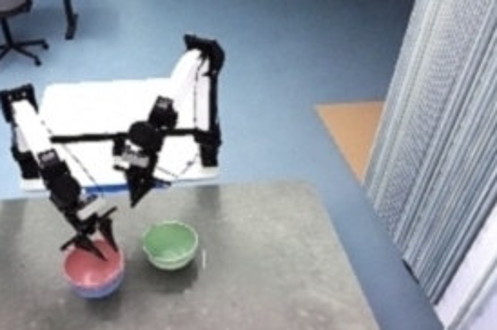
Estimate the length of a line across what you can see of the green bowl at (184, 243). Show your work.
Actual span: about 15.2 cm
Edges: (141, 244), (197, 244)
Span in the image = 197 - 141 = 56 px
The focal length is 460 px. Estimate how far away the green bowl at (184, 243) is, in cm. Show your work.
Depth = focal length * actual span / span in the image = 460 * 15.2 / 56 = 124.9 cm
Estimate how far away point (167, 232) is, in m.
1.279
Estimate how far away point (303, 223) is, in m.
1.358
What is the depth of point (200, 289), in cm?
118.2
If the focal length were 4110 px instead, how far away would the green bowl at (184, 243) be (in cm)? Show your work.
Depth = focal length * actual span / span in the image = 4110 * 15.2 / 56 = 1115.6 cm
